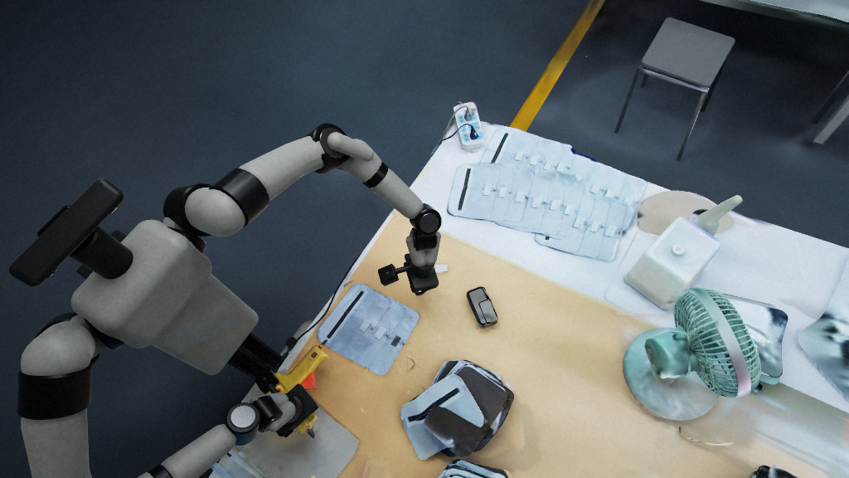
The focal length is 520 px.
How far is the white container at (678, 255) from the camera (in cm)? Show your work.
True size ≈ 22.7 cm
Opposite edges: (643, 298), (701, 228)
Size in pixels = √((701 - 643)² + (298 - 228)²) = 91 px
Depth = focal length × true size / size in pixels = 520 × 22.7 / 91 = 129.7 cm
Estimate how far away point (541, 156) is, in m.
1.60
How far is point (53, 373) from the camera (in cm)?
72.3
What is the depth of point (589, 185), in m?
1.53
